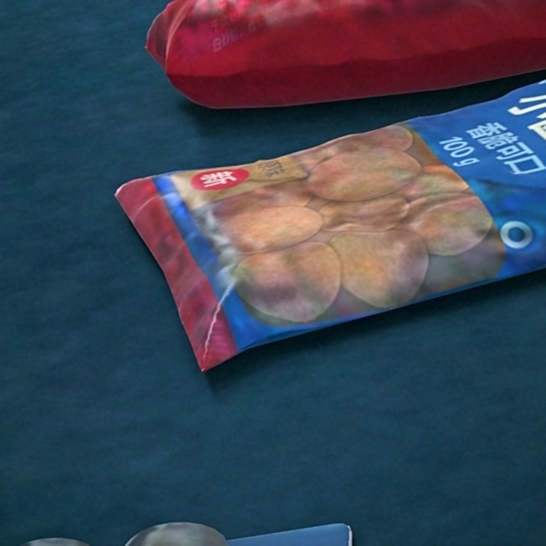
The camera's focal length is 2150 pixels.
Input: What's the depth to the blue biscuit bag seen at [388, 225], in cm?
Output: 57.0 centimetres
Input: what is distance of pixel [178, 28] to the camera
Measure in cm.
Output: 69.4 centimetres
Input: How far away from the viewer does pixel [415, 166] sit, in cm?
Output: 60.2 centimetres
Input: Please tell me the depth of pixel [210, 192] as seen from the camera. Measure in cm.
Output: 60.7 centimetres
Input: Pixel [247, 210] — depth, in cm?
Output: 59.3 centimetres
